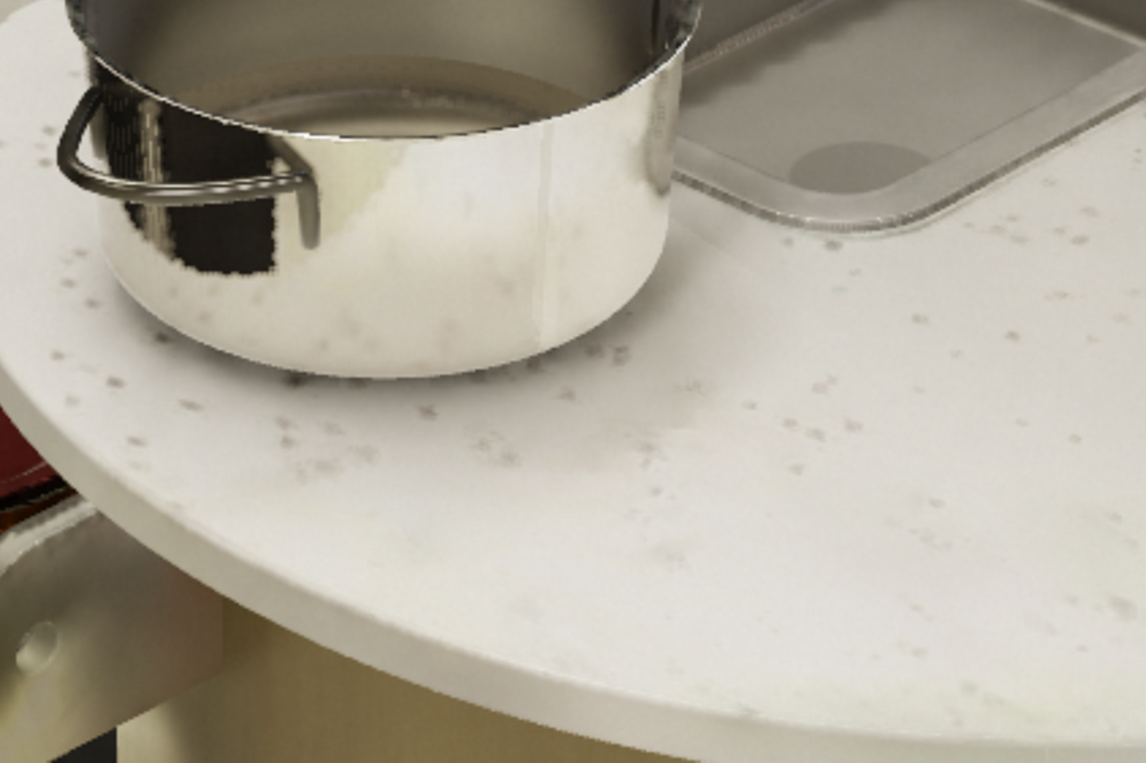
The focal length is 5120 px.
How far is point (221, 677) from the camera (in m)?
1.254
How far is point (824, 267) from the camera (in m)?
1.059
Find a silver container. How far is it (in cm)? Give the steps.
Position in the image: (384, 66)
Edges: (76, 107), (675, 122)
Size in pixels = sqrt((675 - 76)^2 + (122 - 107)^2) = 599 px
True size ≈ 11.9 cm
Distance = focal length * true size / size in pixels = 5120 * 11.9 / 599 = 101.7 cm
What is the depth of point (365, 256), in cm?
99.4
